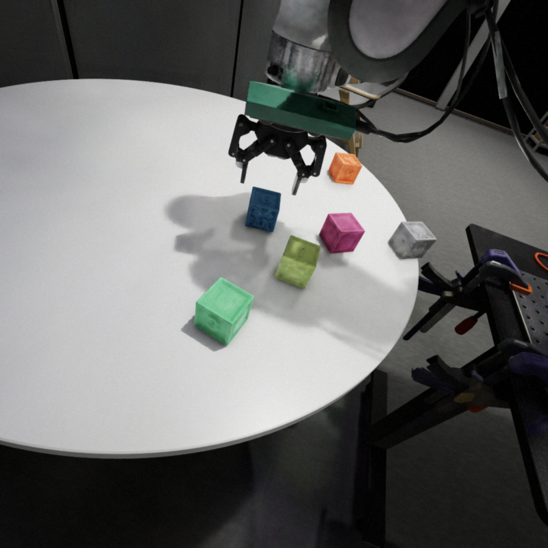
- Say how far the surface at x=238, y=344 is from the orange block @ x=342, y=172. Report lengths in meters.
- 0.525 meters
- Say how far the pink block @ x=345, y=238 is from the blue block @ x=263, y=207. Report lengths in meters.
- 0.160 meters
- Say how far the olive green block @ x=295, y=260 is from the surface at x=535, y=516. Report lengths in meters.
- 1.374 meters
